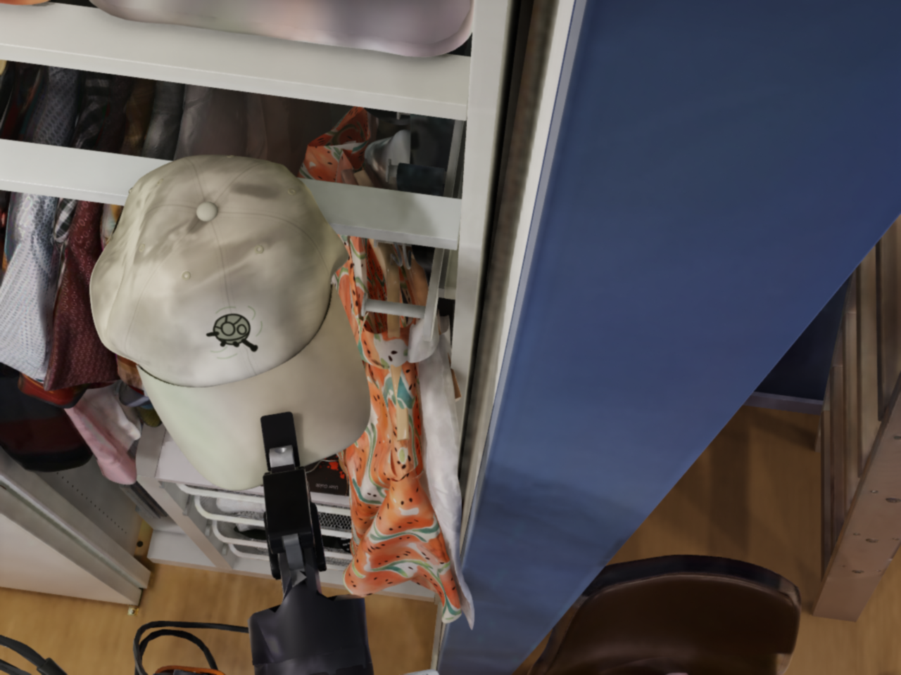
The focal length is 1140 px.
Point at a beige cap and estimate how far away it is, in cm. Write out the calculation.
Location: (249, 322)
Edge pixels: (147, 173), (327, 457)
Size in pixels = √((327 − 147)² + (457 − 173)²) = 336 px
Real size ≈ 24.6 cm
Depth = focal length × real size / size in pixels = 1140 × 24.6 / 336 = 83.5 cm
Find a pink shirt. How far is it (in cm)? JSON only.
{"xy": [101, 435], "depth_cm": 163.5}
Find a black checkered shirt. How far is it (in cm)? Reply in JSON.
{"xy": [67, 216], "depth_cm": 117.3}
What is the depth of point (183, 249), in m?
0.775
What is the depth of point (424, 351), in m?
1.113
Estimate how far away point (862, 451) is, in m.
1.678
